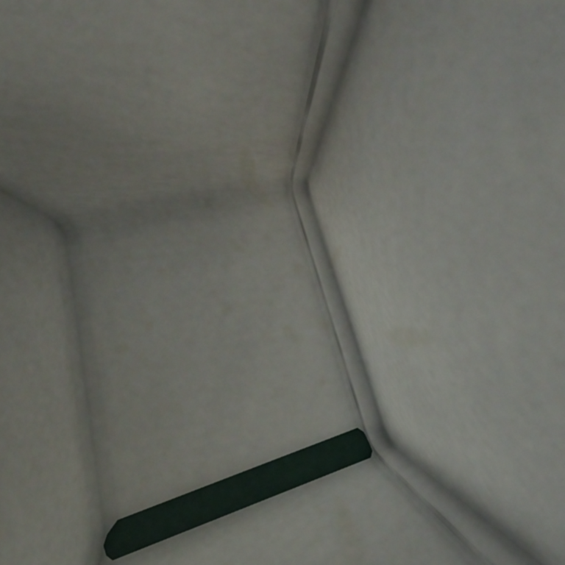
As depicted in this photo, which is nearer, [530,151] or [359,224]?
[530,151]

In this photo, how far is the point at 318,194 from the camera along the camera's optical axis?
6.65 inches

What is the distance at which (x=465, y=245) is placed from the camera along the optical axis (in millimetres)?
72

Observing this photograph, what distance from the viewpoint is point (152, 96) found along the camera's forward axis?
101 millimetres

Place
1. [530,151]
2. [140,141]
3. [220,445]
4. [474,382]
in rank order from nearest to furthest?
1. [530,151]
2. [474,382]
3. [140,141]
4. [220,445]

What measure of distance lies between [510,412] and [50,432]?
0.605ft

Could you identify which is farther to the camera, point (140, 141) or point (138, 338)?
point (138, 338)

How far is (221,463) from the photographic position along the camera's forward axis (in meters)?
0.148

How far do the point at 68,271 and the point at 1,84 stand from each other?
10.2cm

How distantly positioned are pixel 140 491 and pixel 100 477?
23 millimetres

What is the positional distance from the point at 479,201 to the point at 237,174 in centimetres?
13.7

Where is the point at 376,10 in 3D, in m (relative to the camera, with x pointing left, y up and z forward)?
(-0.031, 0.089, 0.082)

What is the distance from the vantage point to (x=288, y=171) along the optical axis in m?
0.174

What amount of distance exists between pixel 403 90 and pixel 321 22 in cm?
4.3

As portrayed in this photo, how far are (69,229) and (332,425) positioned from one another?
0.211 meters

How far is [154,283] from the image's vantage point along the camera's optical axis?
6.50 inches

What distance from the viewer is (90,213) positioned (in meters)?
0.161

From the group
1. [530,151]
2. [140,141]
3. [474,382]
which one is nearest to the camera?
[530,151]

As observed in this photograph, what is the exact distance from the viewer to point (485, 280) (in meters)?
0.068

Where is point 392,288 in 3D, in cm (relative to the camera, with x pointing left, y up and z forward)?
(-4.9, -0.2, 11.2)

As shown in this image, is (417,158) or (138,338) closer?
(417,158)

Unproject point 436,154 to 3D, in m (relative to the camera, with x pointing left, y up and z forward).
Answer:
(-0.045, 0.037, 0.073)

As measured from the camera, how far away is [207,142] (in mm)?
131
